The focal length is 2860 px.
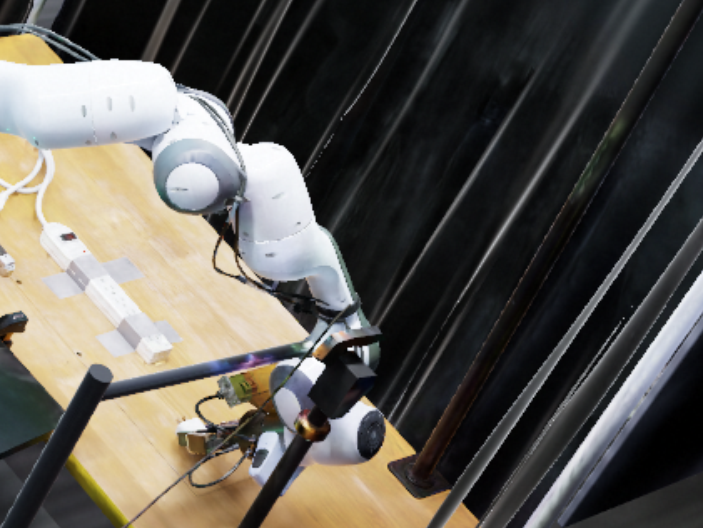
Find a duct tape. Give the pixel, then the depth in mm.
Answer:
[121, 335], 4327 mm

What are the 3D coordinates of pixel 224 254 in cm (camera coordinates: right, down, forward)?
(-20.5, -1.5, 461.2)

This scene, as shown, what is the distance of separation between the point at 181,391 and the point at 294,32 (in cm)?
62.3

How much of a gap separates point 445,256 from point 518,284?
10.36 inches

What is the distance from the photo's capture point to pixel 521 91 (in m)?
4.30

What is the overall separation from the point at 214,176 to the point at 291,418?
42.5 cm

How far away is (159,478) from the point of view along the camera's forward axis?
4.12 metres

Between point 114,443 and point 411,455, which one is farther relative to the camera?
point 411,455

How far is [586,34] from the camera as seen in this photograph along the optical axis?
4.21 metres

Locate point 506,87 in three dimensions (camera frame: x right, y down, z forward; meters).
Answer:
(0.233, -0.265, 4.304)

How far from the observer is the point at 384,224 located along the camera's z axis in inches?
175.58

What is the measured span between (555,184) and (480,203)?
179 mm

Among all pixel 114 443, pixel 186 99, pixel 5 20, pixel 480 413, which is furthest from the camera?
pixel 5 20

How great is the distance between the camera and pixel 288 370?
392.4cm

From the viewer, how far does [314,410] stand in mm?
3768

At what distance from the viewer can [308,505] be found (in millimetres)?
4226

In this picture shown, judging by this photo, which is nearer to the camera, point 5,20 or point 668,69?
point 668,69

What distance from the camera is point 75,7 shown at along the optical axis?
4837 mm
